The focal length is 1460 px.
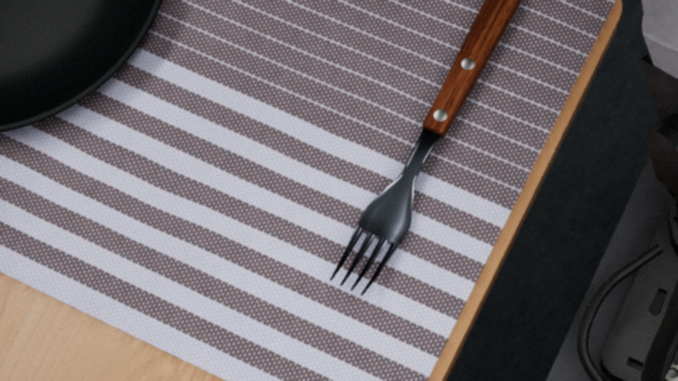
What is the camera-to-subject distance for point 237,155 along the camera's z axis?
795 mm

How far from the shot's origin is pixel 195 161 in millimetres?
795

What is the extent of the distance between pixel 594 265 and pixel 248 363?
2.469 ft

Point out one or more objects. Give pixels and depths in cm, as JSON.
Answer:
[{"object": "fork", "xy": [486, 29], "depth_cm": 80.5}]

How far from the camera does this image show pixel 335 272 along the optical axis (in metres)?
0.75

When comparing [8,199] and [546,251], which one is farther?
[546,251]

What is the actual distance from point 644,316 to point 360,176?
0.550ft

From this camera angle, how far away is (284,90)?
0.81 meters

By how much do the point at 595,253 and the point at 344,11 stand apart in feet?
2.26

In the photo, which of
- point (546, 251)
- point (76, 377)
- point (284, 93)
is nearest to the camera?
point (76, 377)

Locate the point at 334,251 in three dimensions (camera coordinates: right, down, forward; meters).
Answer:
(-0.003, 0.032, 0.771)

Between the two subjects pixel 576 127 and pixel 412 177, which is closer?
pixel 412 177

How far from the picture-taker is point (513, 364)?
1.41 metres

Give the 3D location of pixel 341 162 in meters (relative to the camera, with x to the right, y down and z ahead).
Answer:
(0.001, -0.015, 0.790)

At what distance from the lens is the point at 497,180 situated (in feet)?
2.56

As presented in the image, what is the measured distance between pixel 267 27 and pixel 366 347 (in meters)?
0.20

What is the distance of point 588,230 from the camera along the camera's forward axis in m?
1.46

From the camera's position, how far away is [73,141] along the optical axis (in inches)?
31.64
